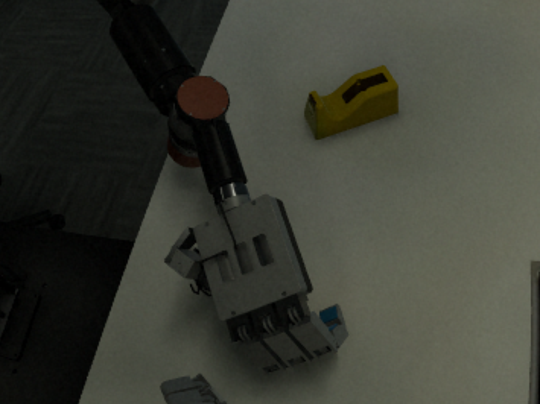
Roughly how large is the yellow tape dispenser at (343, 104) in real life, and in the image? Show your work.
Real size ≈ 16.3 cm
Edge pixels: (304, 118), (398, 86)
Size in pixels = √((398 − 304)² + (118 − 86)²) = 99 px
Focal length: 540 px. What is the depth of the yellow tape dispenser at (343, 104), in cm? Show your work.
Depth = focal length × real size / size in pixels = 540 × 16.3 / 99 = 88.9 cm
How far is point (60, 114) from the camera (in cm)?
205.7
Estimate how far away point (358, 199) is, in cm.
79.5
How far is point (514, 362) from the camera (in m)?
0.60
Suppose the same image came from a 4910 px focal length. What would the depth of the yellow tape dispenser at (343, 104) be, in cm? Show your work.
Depth = focal length × real size / size in pixels = 4910 × 16.3 / 99 = 808.4 cm
